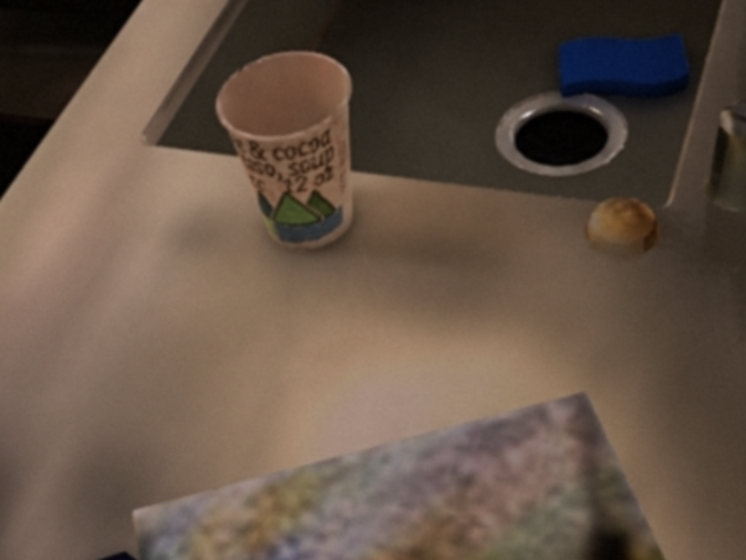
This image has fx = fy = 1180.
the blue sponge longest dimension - 11.6 centimetres
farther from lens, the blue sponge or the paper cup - the blue sponge
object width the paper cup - 7.6 centimetres
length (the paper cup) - 13.1 centimetres
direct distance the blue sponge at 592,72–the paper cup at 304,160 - 49.2 centimetres
